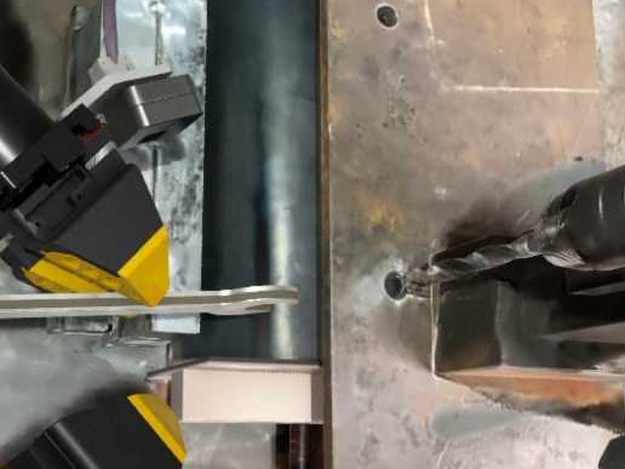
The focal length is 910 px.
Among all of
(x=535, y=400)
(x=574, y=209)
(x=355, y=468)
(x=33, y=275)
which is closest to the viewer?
(x=574, y=209)

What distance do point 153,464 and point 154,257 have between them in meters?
0.121

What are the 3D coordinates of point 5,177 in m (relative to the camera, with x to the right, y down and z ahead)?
(-0.137, -0.025, 0.405)

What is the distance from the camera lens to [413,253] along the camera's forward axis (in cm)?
63.5

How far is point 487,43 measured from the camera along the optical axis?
70.6cm

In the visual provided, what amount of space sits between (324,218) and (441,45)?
171mm

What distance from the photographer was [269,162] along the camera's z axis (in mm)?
640

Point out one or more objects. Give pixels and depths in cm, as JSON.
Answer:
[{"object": "pinkish-white metal block", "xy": [210, 393], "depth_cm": 61.0}, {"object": "dark drill stand", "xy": [588, 321], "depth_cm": 52.6}]

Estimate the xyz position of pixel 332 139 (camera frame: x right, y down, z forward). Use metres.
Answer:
(0.014, -0.065, 0.625)

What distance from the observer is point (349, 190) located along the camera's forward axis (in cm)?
62.3

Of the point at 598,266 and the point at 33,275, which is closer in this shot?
the point at 598,266

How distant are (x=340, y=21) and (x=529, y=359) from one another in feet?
0.877

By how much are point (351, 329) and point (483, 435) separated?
0.402 ft

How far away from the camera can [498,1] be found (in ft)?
2.362

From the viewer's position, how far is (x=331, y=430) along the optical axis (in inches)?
22.85

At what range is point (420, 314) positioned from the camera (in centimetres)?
62.7

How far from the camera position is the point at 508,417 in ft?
2.105

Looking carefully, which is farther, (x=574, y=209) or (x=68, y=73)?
(x=68, y=73)
